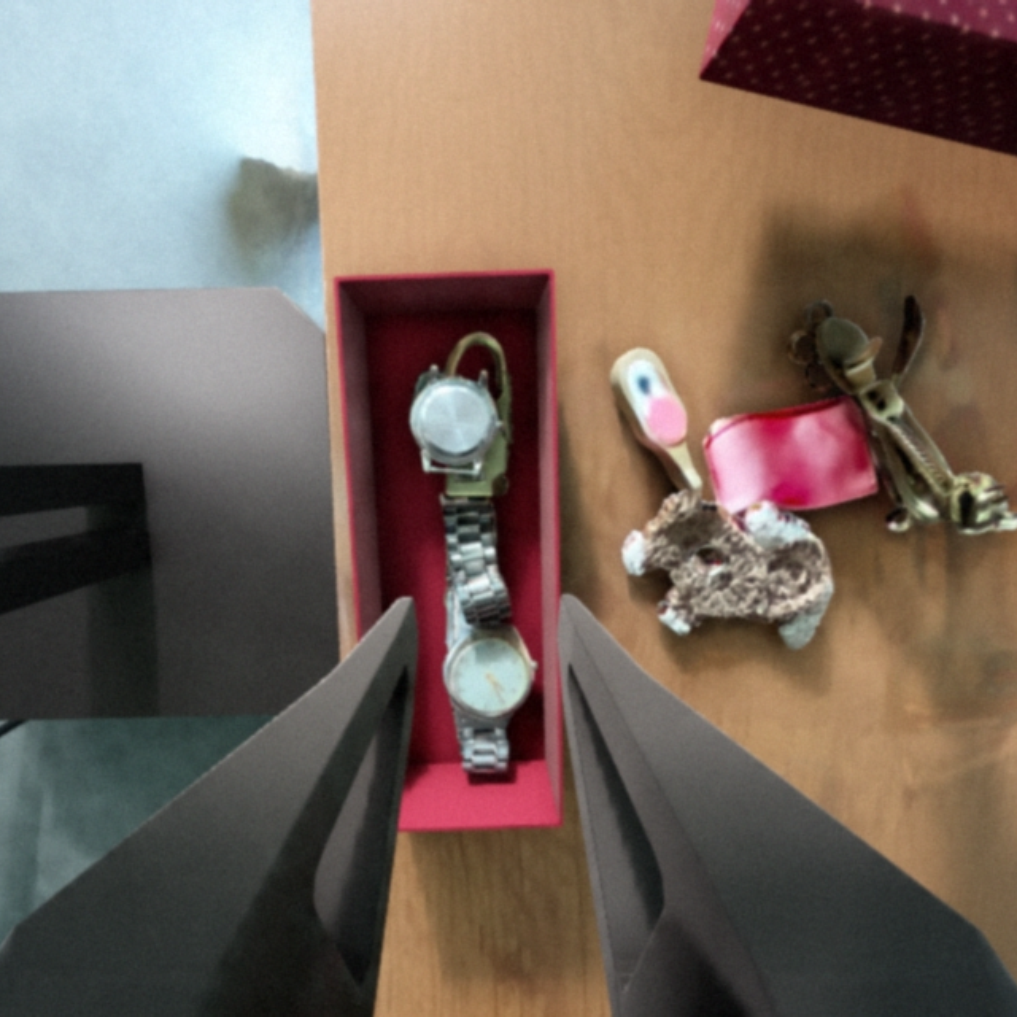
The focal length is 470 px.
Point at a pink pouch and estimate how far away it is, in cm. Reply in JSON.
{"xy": [781, 456], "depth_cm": 16.9}
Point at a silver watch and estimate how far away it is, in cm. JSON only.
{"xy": [491, 671], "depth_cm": 17.4}
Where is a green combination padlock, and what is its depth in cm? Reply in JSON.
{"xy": [490, 456], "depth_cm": 16.3}
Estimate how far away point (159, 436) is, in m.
0.653
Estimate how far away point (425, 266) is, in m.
0.169
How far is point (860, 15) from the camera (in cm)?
10.9
